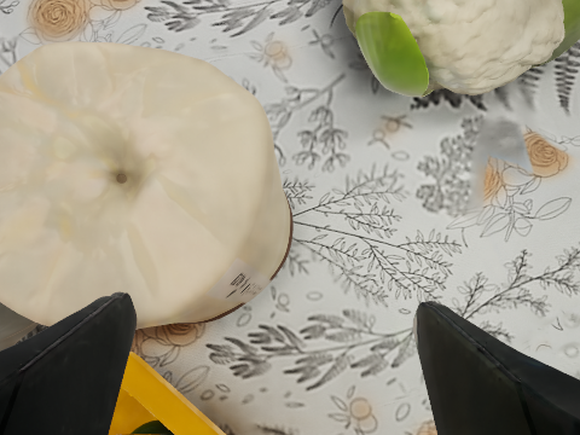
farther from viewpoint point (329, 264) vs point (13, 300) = point (329, 264)
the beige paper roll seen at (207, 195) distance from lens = 203 mm
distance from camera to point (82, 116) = 208 mm
